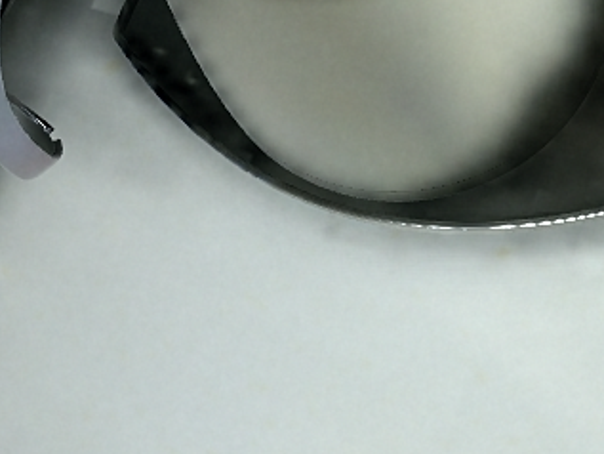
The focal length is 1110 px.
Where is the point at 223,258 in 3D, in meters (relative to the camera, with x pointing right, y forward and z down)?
(-0.027, 0.389, 0.011)

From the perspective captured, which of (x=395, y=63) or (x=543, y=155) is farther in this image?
(x=543, y=155)

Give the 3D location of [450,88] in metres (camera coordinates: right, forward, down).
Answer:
(0.039, 0.288, -0.036)

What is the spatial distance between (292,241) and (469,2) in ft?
0.48

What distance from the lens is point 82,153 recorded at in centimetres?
41.1

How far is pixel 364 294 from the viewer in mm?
375

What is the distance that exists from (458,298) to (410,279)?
1.7cm

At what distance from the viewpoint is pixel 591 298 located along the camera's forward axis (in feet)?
1.17

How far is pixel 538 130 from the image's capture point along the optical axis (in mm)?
338

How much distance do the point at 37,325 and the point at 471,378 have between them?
0.15 metres

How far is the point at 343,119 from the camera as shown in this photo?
301mm

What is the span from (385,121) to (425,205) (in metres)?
0.07

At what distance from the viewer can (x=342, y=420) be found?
366 millimetres

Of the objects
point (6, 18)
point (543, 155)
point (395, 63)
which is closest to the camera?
point (395, 63)

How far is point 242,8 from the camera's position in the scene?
0.855ft

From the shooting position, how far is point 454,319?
0.37 m

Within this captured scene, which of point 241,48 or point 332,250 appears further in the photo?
point 332,250

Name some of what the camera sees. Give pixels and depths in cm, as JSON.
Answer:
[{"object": "coffee carafe", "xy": [416, 67], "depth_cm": 27.5}]
